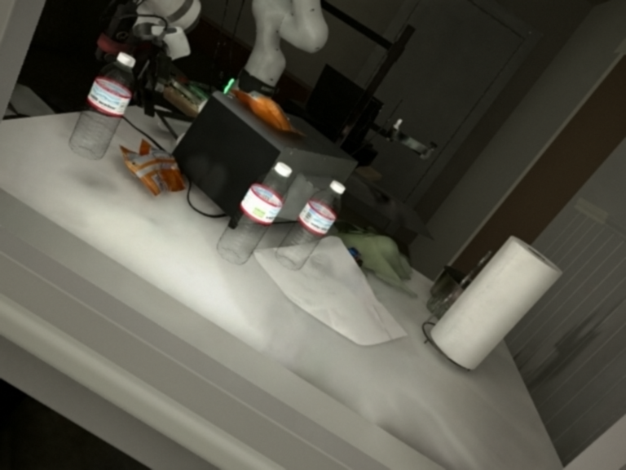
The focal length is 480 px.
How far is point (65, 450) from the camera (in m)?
1.192
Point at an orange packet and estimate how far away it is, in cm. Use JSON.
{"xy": [153, 165], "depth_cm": 87.8}
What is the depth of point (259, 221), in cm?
80.8
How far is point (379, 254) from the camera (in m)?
1.229
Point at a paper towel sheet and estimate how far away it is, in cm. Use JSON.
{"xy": [364, 319], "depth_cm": 93.9}
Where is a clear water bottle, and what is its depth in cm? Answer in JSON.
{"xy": [266, 188], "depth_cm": 78.7}
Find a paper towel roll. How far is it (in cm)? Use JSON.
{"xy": [504, 277], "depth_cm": 94.3}
